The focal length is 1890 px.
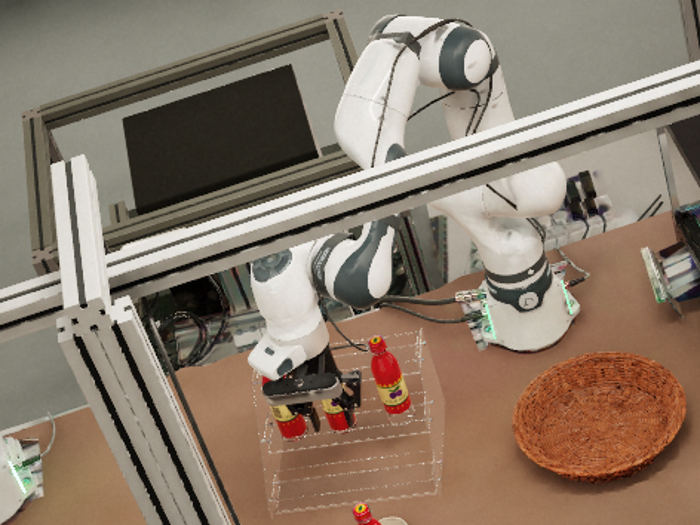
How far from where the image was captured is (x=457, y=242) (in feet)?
15.506

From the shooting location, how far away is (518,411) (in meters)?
3.255

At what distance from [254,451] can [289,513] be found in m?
0.184

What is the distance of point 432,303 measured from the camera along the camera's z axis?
354.3 cm

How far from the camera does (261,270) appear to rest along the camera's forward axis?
2.862m

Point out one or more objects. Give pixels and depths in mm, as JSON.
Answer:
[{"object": "red bottle", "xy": [401, 408], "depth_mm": 3245}, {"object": "brown wicker basket", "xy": [589, 426], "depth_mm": 3238}]

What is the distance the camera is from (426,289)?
4065mm

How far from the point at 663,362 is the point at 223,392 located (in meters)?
0.835

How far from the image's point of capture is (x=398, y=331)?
3583 millimetres

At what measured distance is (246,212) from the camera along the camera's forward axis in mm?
2016

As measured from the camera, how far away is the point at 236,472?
340.7 centimetres

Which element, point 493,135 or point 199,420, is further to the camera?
point 199,420

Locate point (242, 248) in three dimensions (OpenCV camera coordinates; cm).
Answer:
(-11.4, -1.5, 200.6)

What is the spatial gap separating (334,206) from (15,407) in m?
3.044

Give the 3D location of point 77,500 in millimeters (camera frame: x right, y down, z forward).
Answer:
(-499, 436, 3459)

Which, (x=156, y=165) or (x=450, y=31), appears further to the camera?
(x=156, y=165)

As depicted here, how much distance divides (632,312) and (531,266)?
0.810ft

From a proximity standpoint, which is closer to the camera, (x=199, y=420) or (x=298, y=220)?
(x=298, y=220)
